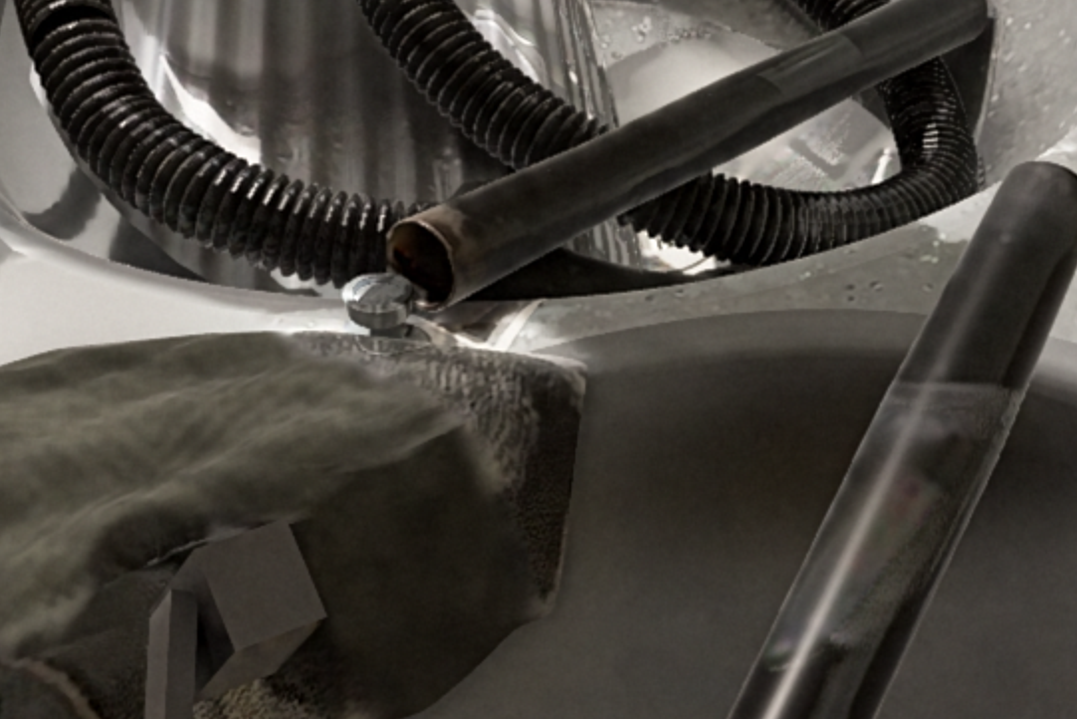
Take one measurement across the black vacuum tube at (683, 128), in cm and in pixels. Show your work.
True size: about 3.3 cm
Endpoints: (669, 101), (705, 172)
Apparent size = sqrt((705 - 669)^2 + (172 - 101)^2) = 80 px
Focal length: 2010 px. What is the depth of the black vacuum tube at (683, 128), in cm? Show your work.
Distance = focal length * true size / apparent size = 2010 * 3.3 / 80 = 82.9 cm
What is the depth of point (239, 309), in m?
0.731
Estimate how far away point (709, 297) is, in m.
0.723
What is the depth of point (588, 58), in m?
1.083
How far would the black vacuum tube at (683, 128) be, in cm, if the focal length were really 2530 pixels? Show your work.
Distance = focal length * true size / apparent size = 2530 * 3.3 / 80 = 104.4 cm
